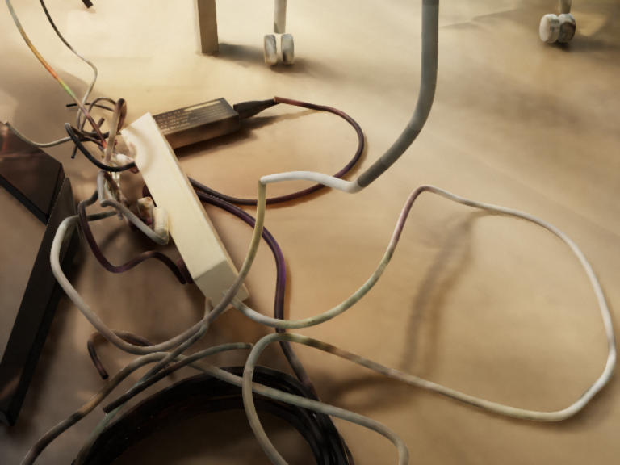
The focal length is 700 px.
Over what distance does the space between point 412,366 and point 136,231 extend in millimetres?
370

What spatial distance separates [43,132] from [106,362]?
0.453 m

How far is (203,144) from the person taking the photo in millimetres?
1014

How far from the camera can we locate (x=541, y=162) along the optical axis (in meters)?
0.996

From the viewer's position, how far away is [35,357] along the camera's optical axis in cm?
71.3

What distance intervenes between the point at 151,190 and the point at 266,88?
38.3cm

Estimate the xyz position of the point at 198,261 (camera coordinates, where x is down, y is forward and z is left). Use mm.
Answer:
(29, 721, 114)

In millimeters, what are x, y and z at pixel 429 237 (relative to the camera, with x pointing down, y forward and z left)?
(7, 873, -149)

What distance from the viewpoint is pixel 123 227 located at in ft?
2.881

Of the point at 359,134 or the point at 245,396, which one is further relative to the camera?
the point at 359,134

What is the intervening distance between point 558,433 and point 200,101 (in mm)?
714

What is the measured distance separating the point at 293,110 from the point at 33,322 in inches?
20.71

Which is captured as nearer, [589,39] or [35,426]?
[35,426]

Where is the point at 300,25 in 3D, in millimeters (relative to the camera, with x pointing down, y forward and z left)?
(-384, 1306, 17)

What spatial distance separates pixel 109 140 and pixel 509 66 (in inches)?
27.81

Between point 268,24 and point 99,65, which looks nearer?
point 99,65

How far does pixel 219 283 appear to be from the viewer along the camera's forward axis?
724 millimetres

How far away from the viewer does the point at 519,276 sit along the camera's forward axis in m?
0.826

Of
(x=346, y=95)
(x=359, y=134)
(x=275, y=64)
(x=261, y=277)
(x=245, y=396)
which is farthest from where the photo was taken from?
(x=275, y=64)

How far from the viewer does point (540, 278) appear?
0.823 m

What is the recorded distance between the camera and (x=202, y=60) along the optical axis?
1.199 meters

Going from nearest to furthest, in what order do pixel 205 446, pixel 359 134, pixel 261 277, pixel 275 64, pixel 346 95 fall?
1. pixel 205 446
2. pixel 261 277
3. pixel 359 134
4. pixel 346 95
5. pixel 275 64

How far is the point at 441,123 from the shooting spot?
1.066 metres
